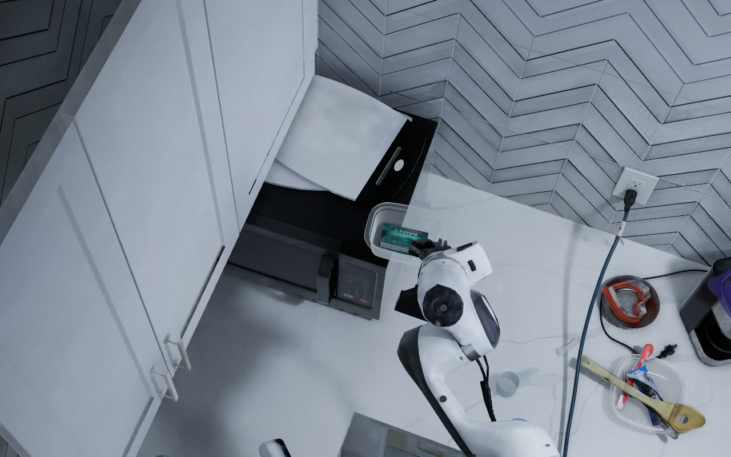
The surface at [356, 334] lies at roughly 2.53 meters from the camera.
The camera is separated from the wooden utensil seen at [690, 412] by 2.42 meters.
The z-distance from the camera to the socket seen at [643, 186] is 2.43 meters.
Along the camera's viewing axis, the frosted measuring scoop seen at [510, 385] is 2.49 meters out.
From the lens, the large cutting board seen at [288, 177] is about 2.32 meters away.
